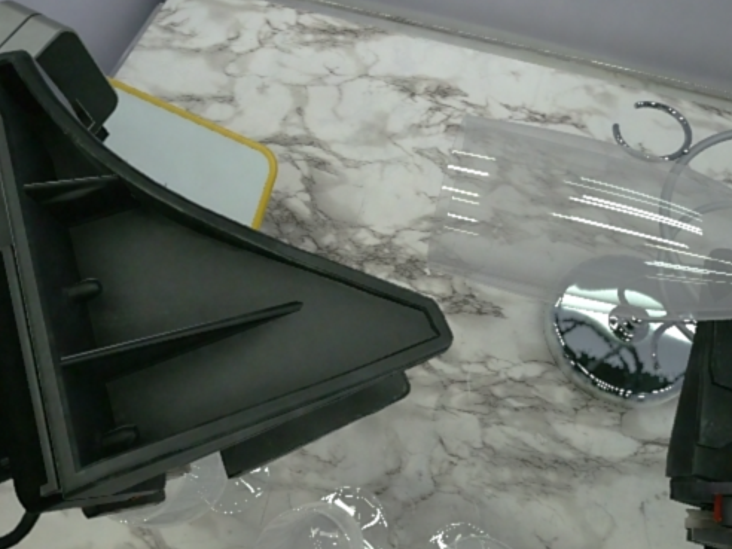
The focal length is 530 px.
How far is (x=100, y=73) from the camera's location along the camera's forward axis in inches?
7.49

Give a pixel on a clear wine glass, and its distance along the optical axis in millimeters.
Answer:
(525,243), 150 millimeters

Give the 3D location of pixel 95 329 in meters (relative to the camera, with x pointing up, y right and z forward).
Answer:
(-0.012, -0.059, 0.119)

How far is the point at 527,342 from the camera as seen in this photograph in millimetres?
513

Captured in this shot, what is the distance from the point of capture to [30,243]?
106 mm

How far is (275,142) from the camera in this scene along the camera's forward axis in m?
0.622

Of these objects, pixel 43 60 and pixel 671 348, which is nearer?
pixel 43 60

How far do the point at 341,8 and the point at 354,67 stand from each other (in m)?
0.136

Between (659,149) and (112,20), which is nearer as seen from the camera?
(659,149)

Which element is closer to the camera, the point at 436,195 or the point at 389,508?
the point at 389,508

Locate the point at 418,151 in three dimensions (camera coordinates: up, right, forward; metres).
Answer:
(0.143, 0.062, 0.602)

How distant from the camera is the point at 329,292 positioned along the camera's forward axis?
126mm

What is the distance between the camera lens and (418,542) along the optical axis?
46.1 centimetres

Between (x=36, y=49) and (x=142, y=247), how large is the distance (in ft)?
0.291

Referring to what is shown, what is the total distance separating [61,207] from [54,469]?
5.7 centimetres

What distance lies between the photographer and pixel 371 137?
614mm

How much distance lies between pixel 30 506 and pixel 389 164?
54.0cm

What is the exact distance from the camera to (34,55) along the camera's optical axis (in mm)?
164
